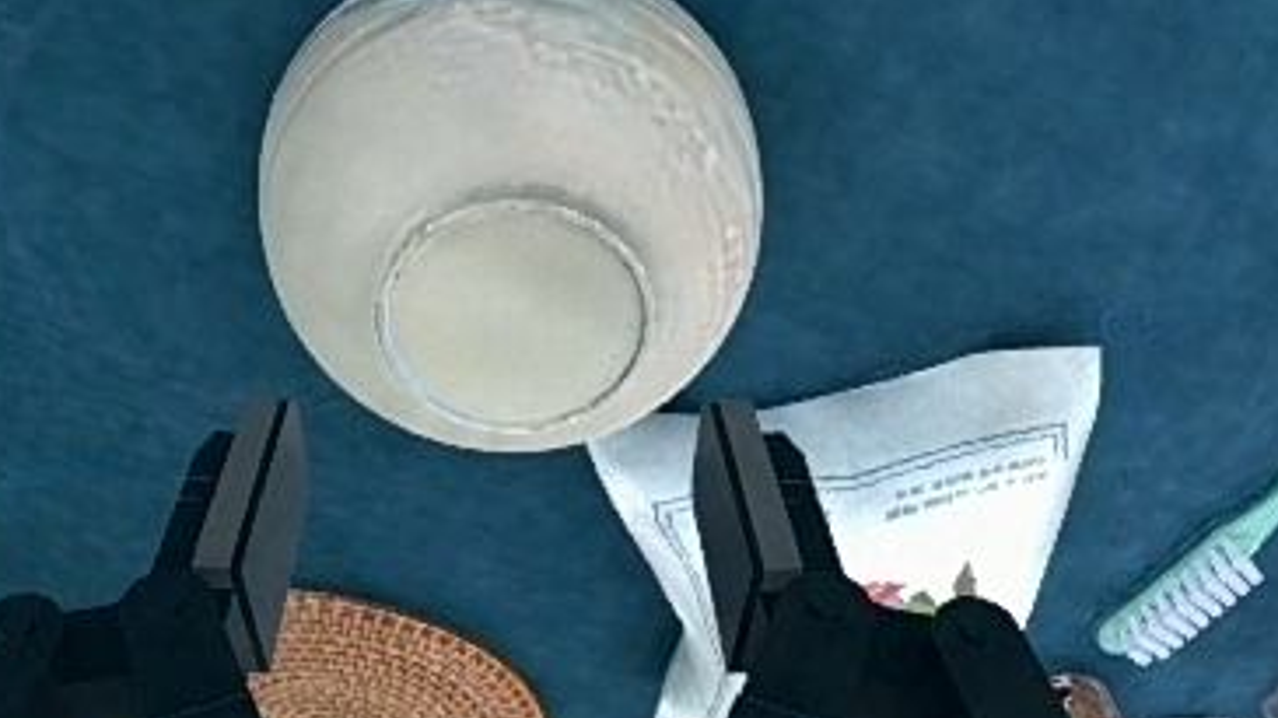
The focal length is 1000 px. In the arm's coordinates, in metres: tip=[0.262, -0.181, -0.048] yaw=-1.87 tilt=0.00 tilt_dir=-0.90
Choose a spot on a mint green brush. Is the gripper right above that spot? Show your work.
Mint green brush: pixel (1178, 590)
Spot straight below the gripper: (500, 326)
Error right in the image ≈ 0.250 m
Error up in the image ≈ -0.152 m
Image right, in the arm's axes = (cos(yaw), sin(yaw)) = (cos(-1.87), sin(-1.87)) = (-0.295, -0.956)
Image up, in the arm's axes = (-sin(yaw), cos(yaw)) = (0.956, -0.295)
Move = error right × image right + error up × image up = 0.250 × (-0.295, -0.956) + (-0.152) × (0.956, -0.295) = (-0.219, -0.194) m
New position = tip + move = (0.262, -0.181) + (-0.219, -0.194) = (0.043, -0.375) m
Length of the move = √((-0.219)² + (-0.194)²) = 0.293 m
Lined up (within 0.02 m)? 0.293 ≥ 0.02, so no
